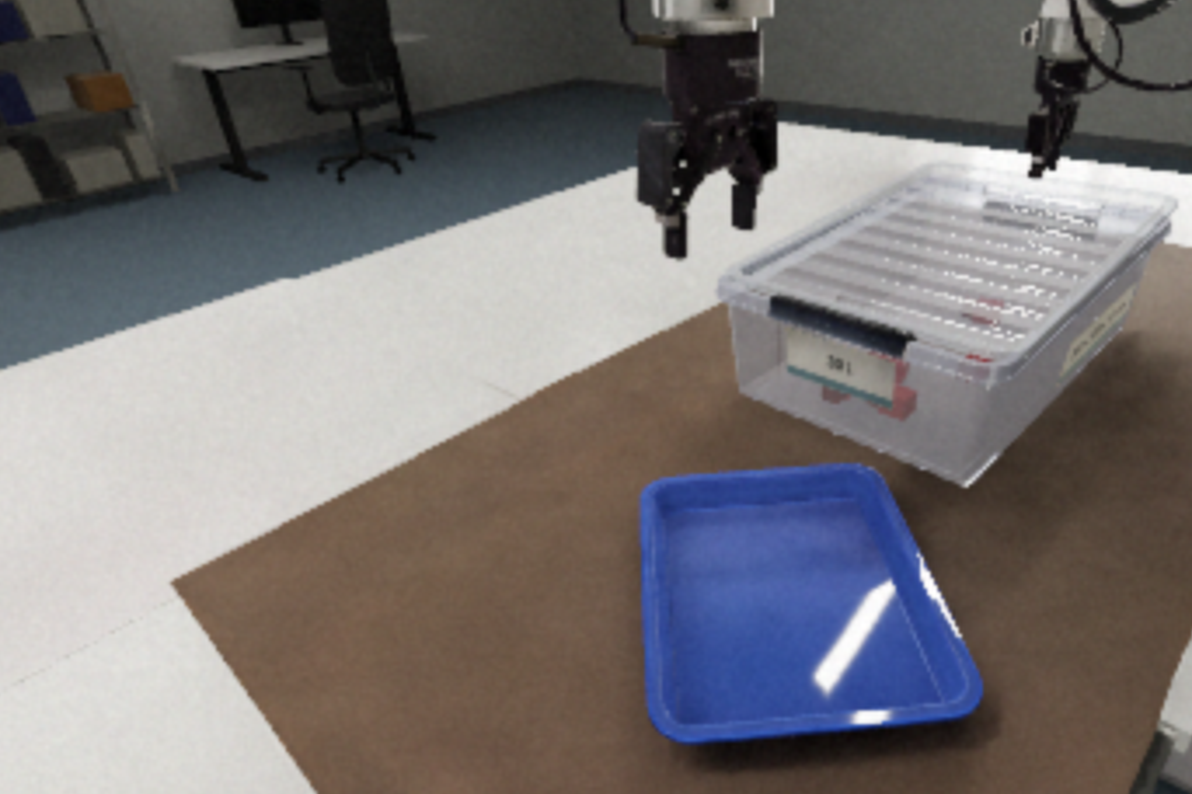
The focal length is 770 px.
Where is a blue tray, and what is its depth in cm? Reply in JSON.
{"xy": [740, 639], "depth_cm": 70.0}
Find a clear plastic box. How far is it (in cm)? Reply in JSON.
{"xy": [939, 409], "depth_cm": 83.8}
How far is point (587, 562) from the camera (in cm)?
80.0
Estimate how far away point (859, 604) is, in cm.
73.0
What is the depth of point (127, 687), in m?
0.691
